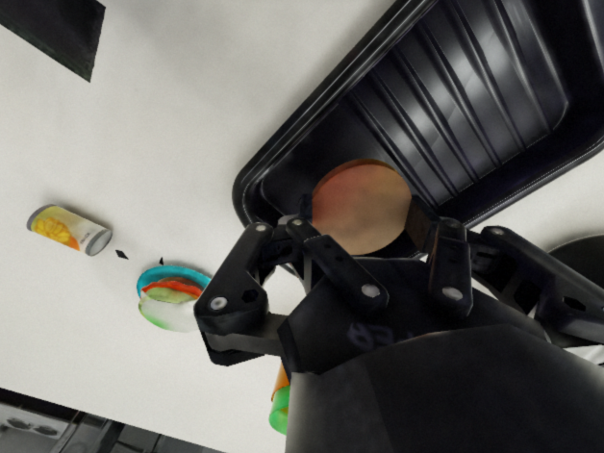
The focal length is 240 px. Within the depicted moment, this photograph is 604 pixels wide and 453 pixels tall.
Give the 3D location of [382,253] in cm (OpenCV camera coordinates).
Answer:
(7.4, 2.5, 22.2)

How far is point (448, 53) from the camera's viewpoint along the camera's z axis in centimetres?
15.0

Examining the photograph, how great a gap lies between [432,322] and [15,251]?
39.6cm

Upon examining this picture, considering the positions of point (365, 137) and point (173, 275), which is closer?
point (365, 137)

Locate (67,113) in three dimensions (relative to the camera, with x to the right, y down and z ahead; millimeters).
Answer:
(-179, -87, 184)

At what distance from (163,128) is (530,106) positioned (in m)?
0.263

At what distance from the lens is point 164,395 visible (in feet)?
1.360

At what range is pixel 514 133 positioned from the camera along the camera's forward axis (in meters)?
0.171

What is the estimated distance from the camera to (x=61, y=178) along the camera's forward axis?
21.2 centimetres

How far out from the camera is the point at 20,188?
8.63 inches

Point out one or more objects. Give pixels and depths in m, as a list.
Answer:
- small blue plate (169, 269): 0.250 m
- toy burger lettuce (170, 297): 0.236 m

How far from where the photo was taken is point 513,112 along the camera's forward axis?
165 millimetres

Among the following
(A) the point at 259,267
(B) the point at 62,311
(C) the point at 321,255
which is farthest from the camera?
(B) the point at 62,311

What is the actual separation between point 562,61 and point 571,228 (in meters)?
0.146

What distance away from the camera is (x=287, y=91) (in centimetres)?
16.9

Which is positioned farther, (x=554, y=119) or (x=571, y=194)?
(x=571, y=194)

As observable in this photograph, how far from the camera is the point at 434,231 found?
127mm

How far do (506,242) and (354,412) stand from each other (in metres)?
0.108
